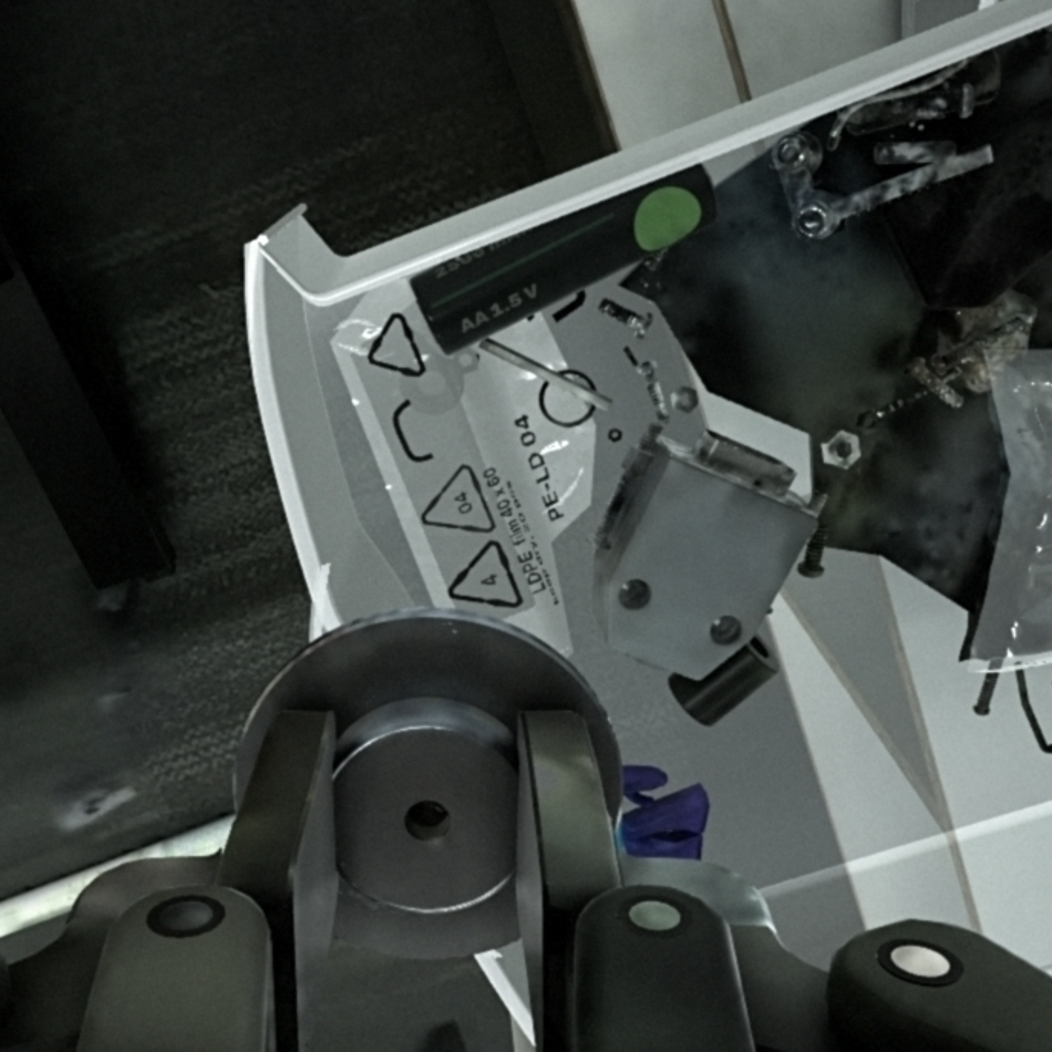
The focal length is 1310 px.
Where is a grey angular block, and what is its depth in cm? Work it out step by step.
Position in the image: (702, 591)
Endpoints: (636, 661), (745, 444)
Size in pixels = √((745 − 636)² + (661 − 444)²) = 243 px
True size ≈ 4.1 cm
Depth = focal length × true size ÷ size in pixels = 1310 × 4.1 ÷ 243 = 22.1 cm
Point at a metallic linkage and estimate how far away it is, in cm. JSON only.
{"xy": [801, 156], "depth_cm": 20.1}
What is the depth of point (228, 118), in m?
1.059
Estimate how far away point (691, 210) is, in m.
0.205
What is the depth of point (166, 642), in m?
1.229
